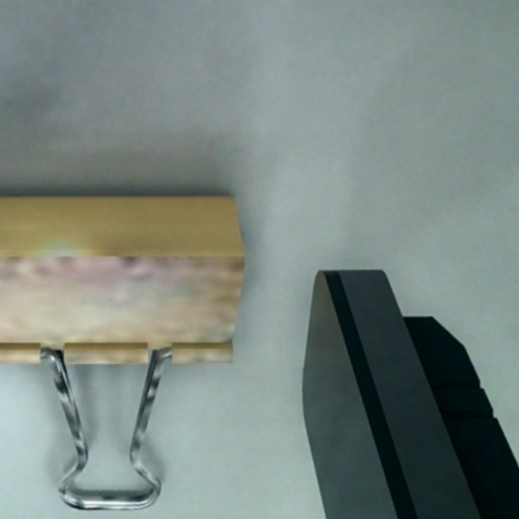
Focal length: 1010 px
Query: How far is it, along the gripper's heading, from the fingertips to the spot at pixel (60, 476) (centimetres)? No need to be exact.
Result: 2 cm.
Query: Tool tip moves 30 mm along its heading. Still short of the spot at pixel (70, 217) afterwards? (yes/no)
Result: No.
